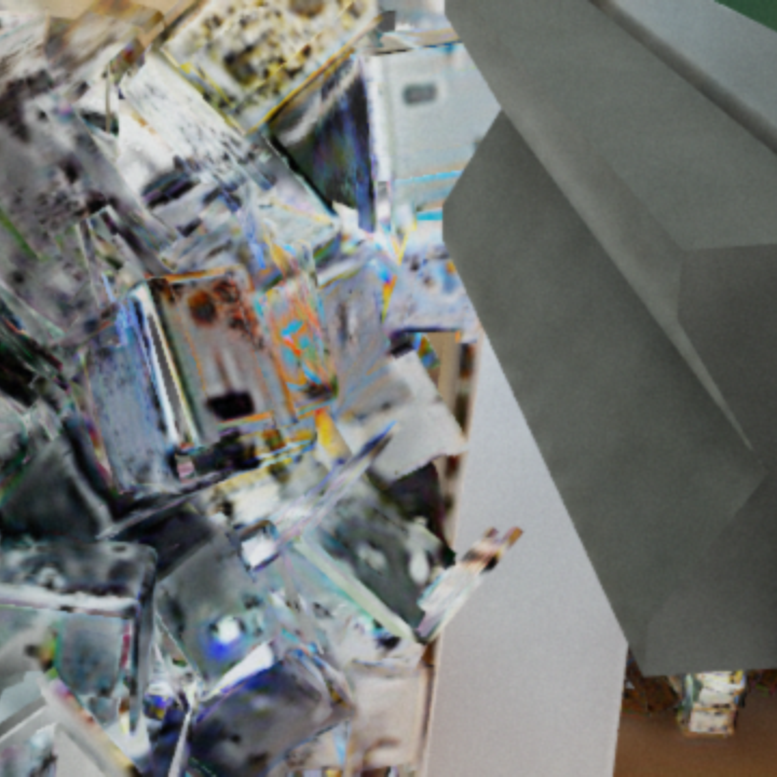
point (247, 544) distance (gripper tips) ... 9 inches.
TCP-closest point (214, 253) or point (16, 439) ... Point (214, 253).
